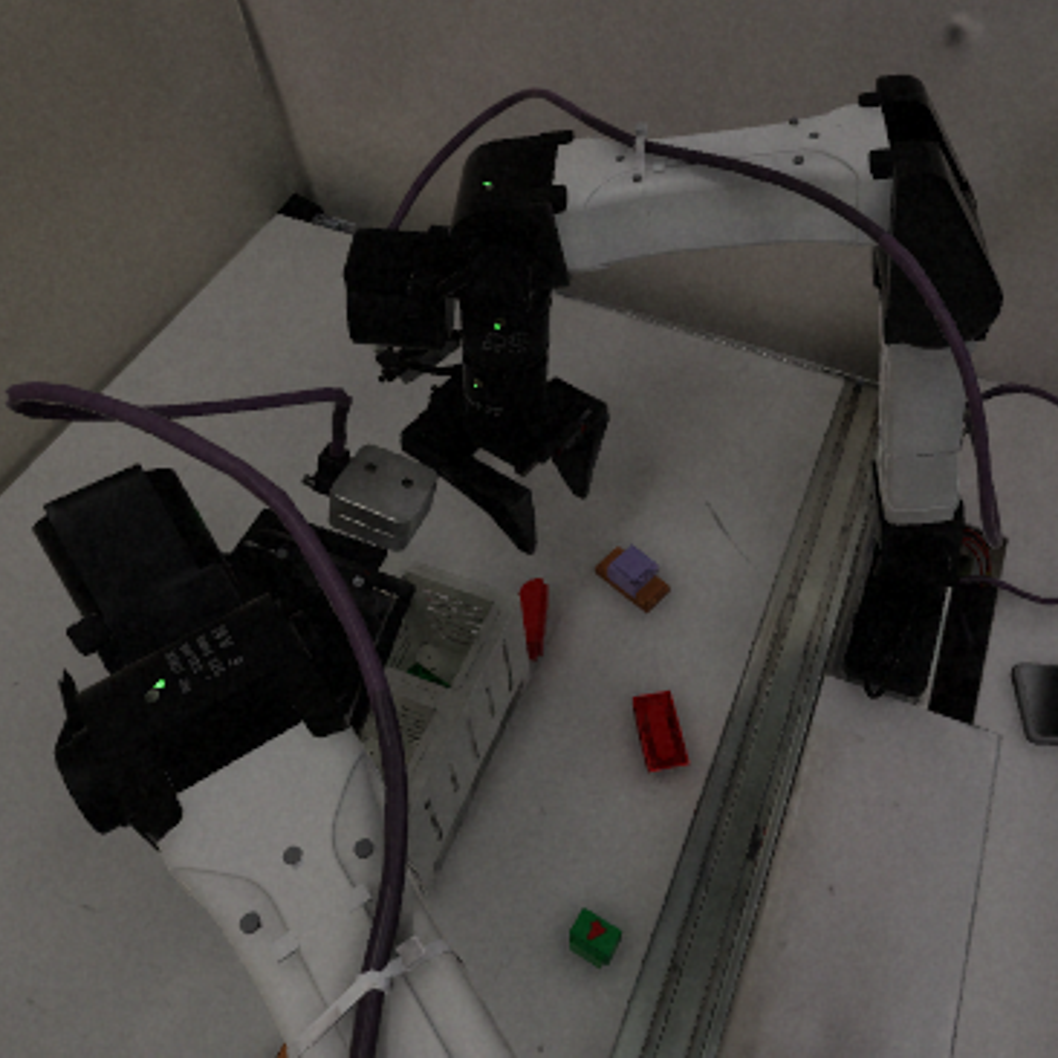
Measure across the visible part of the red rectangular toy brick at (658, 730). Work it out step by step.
Physical size ≈ 6.2 cm
Edges: (650, 694), (668, 768)
Size in pixels = √((668 − 650)² + (768 − 694)²) = 76 px
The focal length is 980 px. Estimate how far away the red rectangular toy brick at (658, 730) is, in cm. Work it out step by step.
Depth = focal length × physical size ÷ size in pixels = 980 × 6.2 ÷ 76 = 79.9 cm
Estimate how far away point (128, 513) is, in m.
0.361
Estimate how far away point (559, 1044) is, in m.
0.667
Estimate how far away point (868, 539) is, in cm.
92.5
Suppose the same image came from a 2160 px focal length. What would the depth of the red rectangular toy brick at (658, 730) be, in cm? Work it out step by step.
Depth = focal length × physical size ÷ size in pixels = 2160 × 6.2 ÷ 76 = 176.2 cm
